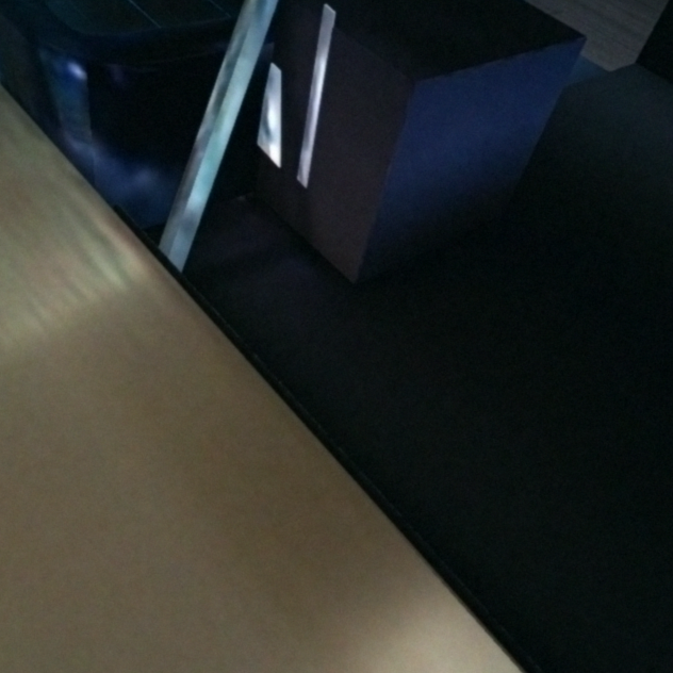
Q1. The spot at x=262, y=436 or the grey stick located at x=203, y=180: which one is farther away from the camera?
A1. grey stick located at x=203, y=180

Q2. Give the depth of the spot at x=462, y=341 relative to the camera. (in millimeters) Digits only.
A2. 186

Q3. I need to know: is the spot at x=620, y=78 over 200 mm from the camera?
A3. Yep.

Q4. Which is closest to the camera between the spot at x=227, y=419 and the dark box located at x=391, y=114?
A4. spot at x=227, y=419

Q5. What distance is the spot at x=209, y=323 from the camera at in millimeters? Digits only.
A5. 135

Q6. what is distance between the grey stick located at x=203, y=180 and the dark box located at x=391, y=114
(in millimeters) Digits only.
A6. 50

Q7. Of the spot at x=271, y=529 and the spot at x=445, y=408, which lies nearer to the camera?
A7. spot at x=271, y=529

